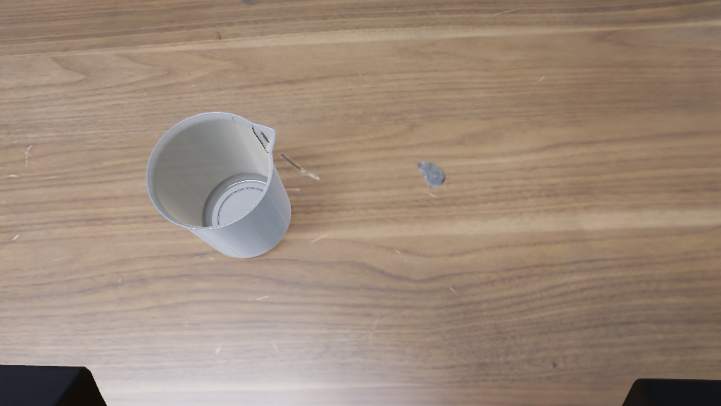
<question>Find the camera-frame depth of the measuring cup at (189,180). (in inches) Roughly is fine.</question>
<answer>14</answer>
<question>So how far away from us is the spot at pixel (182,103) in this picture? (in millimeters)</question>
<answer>438</answer>
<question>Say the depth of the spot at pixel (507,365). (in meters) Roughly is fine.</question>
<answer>0.36</answer>
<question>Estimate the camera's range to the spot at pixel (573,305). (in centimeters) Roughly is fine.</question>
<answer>37</answer>
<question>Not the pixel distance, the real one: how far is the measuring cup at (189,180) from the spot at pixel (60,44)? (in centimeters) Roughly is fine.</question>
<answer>22</answer>
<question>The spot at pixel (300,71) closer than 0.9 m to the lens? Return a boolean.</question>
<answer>true</answer>
